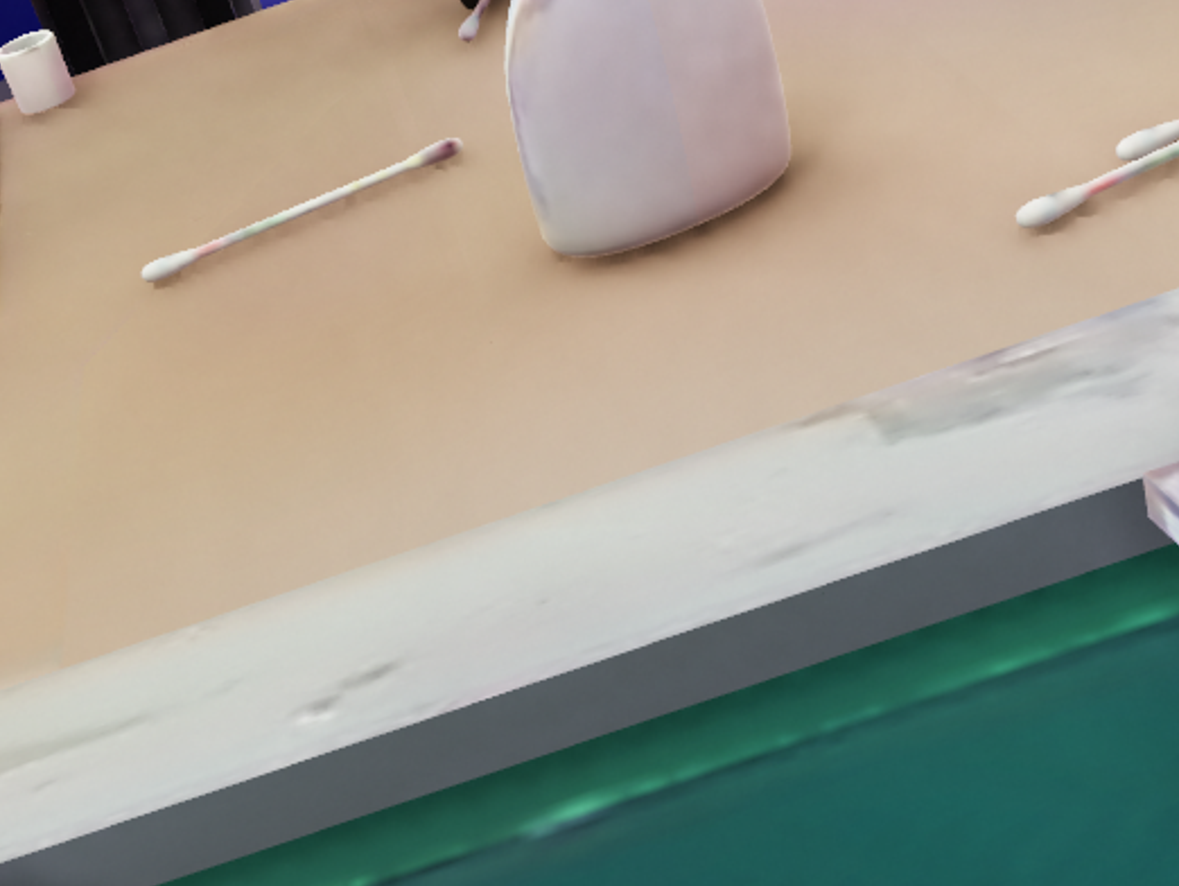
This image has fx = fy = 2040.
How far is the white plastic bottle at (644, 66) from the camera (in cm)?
35.8
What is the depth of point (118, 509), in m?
0.338
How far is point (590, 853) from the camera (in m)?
0.246
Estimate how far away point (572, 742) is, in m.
0.265
